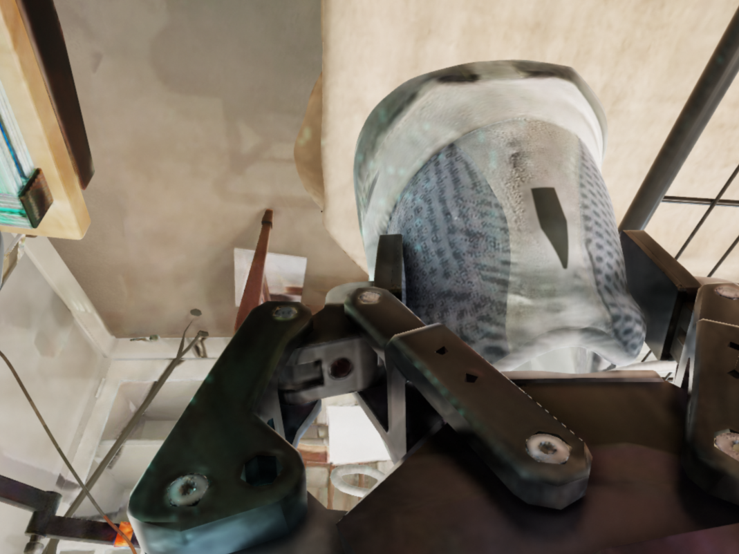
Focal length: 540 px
**Question:** Which way should you move, and how far in each direction, so you point directly at the black metal shoe rack located at (723, 74)?
**Answer:** 4.5in right / 1.7in up

**Question:** After a 7in push forward along its pointing axis, is the end effector still shy of the black metal shoe rack located at (723, 74)? Write 1 for yes and 0 for no.
**Answer:** 0

